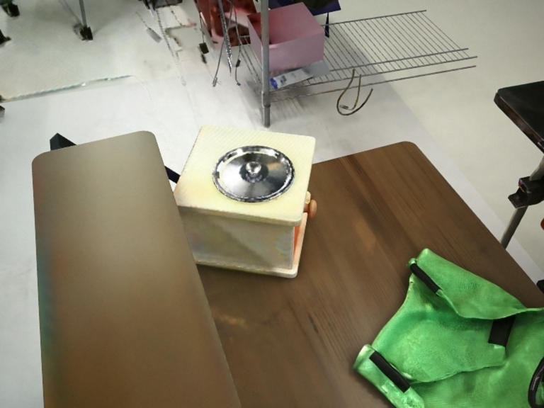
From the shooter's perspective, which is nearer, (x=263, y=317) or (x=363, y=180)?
(x=263, y=317)

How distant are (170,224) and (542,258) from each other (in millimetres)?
1385

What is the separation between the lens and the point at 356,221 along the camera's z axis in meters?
0.720

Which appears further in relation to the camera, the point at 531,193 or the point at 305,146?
the point at 531,193

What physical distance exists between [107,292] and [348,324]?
27.6cm

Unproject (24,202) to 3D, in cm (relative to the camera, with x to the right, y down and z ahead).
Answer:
(-82.4, -0.6, 174.3)

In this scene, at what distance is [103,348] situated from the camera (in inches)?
17.68

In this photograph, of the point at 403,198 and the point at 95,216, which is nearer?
the point at 95,216

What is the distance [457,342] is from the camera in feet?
1.928

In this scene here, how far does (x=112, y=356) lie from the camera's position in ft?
1.456

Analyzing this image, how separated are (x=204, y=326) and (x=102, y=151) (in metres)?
0.280

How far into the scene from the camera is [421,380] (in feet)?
1.811

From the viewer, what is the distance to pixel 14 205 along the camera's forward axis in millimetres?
1733

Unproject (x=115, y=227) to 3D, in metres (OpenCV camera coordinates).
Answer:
(-0.163, 0.024, 0.545)

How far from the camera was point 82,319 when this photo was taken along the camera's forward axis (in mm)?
470

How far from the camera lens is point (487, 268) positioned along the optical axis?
66.4 centimetres

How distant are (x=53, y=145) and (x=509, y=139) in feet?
5.808
